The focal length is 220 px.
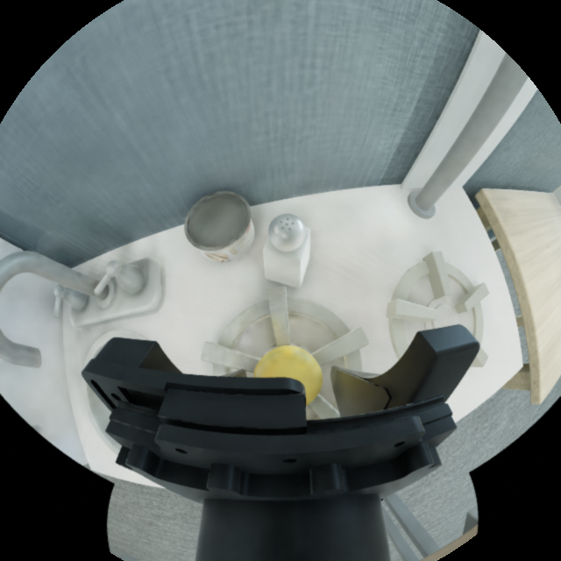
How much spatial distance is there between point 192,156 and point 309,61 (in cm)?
11.3

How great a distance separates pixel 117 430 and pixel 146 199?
0.673 ft

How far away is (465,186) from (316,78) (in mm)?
302

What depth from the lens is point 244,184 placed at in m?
0.20

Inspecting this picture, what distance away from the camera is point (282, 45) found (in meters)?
0.08

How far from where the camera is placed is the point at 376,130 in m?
0.15

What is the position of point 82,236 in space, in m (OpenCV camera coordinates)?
(-0.236, -0.053, 0.186)

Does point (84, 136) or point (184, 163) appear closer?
point (84, 136)

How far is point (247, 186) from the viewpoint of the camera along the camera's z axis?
7.91 inches

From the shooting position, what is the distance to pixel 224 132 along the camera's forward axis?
136 mm

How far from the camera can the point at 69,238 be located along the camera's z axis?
7.04 inches

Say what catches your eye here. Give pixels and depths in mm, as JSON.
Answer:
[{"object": "can", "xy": [223, 240], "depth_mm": 182}, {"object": "tap handle", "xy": [136, 280], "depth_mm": 186}]

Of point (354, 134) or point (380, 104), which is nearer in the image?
point (380, 104)

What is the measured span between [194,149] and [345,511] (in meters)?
0.21

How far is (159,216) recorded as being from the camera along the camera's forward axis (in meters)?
0.21

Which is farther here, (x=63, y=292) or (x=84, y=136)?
(x=63, y=292)

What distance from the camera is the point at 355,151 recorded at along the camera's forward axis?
0.576ft

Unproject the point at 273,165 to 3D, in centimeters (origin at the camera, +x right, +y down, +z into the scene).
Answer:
(-0.7, -10.4, 18.1)
